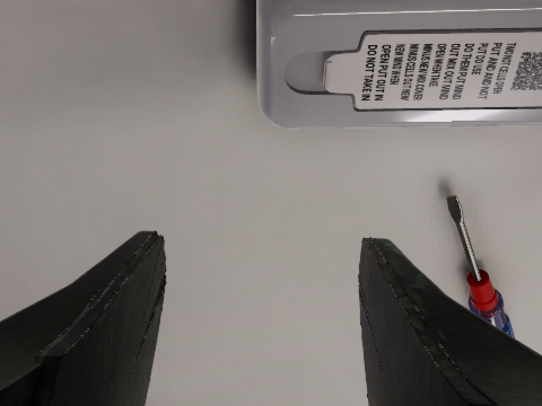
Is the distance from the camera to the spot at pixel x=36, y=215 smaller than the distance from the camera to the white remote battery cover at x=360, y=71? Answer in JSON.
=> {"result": false}
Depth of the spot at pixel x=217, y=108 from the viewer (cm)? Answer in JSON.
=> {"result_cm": 21.9}
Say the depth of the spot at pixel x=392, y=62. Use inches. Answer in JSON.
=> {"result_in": 7.2}
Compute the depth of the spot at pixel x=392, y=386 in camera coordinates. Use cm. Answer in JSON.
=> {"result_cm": 11.4}
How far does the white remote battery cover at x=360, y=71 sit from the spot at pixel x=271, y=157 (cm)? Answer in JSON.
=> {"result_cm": 5.8}
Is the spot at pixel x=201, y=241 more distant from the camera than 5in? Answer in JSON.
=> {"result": true}
